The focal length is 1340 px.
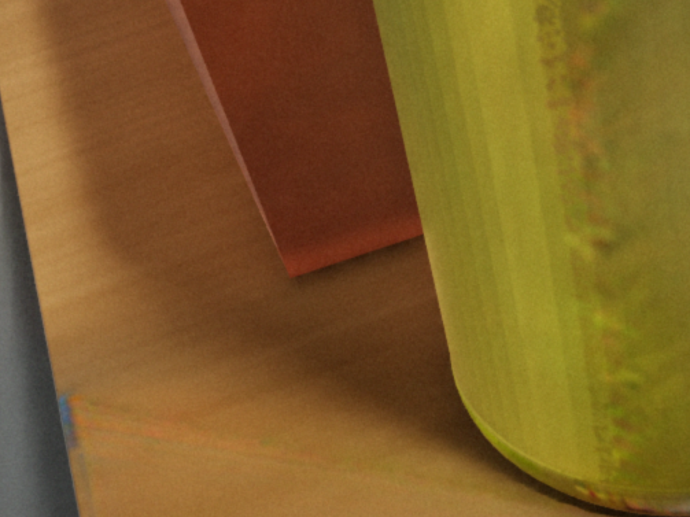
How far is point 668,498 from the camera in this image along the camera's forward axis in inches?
7.08

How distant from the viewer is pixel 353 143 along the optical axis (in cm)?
22.6

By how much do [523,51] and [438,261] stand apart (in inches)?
1.80

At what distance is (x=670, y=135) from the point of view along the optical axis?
14.5cm

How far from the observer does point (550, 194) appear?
0.505 feet

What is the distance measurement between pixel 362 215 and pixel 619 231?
0.087m

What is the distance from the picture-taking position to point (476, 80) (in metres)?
0.149

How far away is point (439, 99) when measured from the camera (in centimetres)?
15.7

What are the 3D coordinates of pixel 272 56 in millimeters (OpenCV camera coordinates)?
(-11, -32, 212)

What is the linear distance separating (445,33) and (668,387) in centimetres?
5.3

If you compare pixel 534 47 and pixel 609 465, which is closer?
pixel 534 47

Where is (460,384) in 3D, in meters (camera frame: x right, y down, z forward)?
(0.017, 0.019, 0.200)

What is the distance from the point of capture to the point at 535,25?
0.460 ft

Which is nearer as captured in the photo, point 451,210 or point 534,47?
point 534,47

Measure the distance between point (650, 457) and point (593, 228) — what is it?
0.038 metres

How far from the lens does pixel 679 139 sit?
5.71 inches

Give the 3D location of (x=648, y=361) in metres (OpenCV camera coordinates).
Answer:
(0.036, 0.012, 0.166)

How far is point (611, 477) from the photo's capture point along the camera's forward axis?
18.1cm

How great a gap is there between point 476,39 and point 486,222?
0.087 feet
